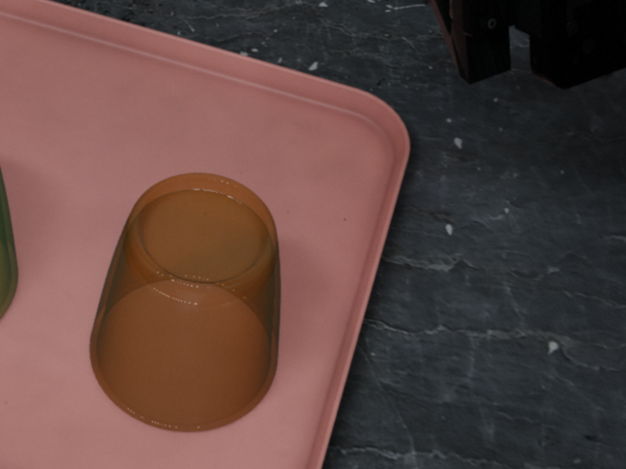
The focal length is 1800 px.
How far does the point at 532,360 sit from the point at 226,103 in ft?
0.665

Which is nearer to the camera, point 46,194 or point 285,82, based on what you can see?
point 46,194

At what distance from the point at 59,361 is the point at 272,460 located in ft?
0.345

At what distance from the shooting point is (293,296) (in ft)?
2.764

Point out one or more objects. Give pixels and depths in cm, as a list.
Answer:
- short amber glass (219,308): 73.2 cm

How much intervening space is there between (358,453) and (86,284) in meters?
0.148

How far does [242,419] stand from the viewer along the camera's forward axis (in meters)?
0.798

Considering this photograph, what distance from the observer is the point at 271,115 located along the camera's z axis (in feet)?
2.980

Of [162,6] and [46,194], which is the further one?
[162,6]

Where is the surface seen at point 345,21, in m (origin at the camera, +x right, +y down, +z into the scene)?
(0.017, -0.114, 0.962)

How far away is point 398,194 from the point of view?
0.894 m

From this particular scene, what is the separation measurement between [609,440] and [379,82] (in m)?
0.231

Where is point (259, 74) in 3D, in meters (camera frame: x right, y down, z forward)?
(-0.027, -0.081, 0.916)

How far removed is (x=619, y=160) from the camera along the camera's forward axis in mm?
930

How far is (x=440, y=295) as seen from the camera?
2.823ft

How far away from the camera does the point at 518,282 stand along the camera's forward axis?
0.872 metres

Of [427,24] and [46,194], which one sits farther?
[427,24]

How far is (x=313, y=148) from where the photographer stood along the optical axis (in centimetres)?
89.9
